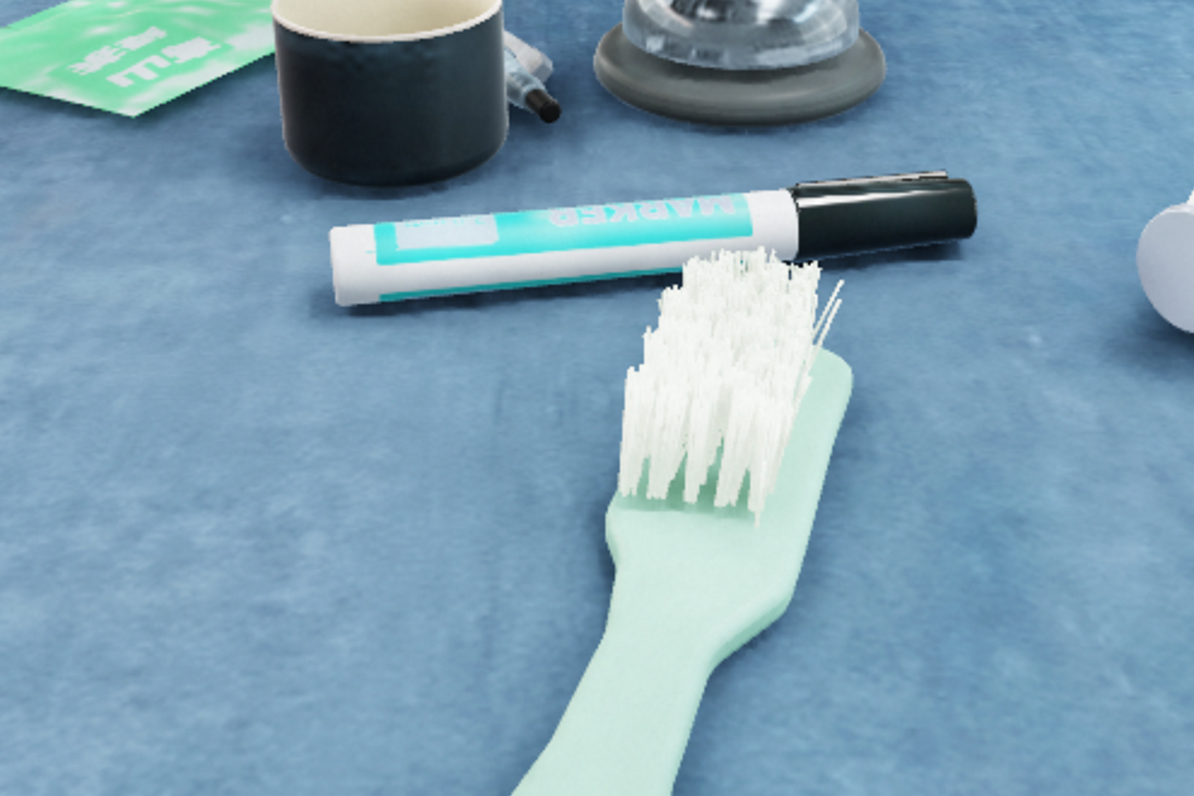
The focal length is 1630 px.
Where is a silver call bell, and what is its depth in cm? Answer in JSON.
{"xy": [707, 49], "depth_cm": 43.5}
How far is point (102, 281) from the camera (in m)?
0.362
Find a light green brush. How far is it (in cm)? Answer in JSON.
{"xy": [729, 355], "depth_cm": 28.4}
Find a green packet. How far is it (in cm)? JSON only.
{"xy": [153, 22], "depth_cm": 48.9}
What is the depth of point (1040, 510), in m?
0.289
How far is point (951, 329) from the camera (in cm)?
34.5
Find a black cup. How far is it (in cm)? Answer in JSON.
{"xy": [394, 119], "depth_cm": 39.0}
